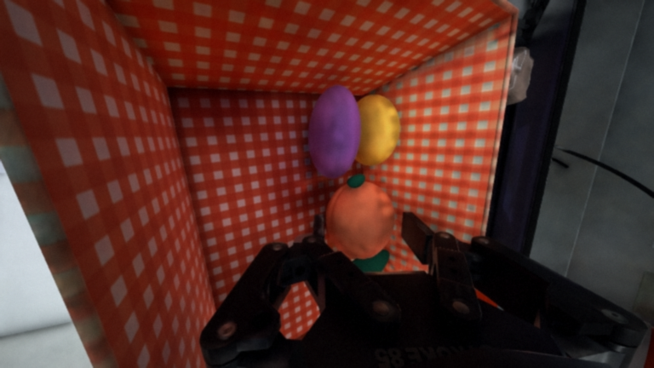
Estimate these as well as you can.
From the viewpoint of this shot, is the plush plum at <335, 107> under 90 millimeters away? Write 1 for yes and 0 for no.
0
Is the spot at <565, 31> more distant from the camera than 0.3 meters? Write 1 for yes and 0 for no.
0
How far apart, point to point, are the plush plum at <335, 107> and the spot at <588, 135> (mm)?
Best guess: 525 millimeters.
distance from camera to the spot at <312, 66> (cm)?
Around 12.0 centimeters.
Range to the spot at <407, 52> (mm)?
I'd say 126 millimeters.
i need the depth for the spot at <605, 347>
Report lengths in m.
Its depth is about 0.068 meters.
